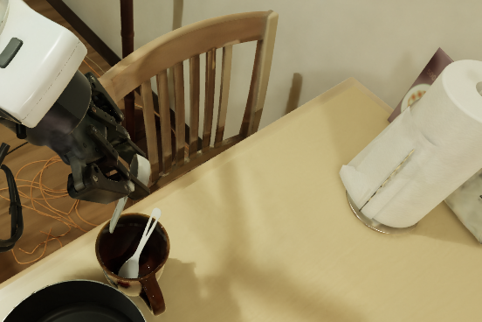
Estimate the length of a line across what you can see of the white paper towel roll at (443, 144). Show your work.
Real span ≈ 28.3 cm
Edges: (416, 222), (474, 60)
Apparent span = sqrt((474 - 416)^2 + (222 - 60)^2) = 172 px
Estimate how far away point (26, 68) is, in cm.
25.0
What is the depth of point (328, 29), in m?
1.005
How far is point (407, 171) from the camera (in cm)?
67.2
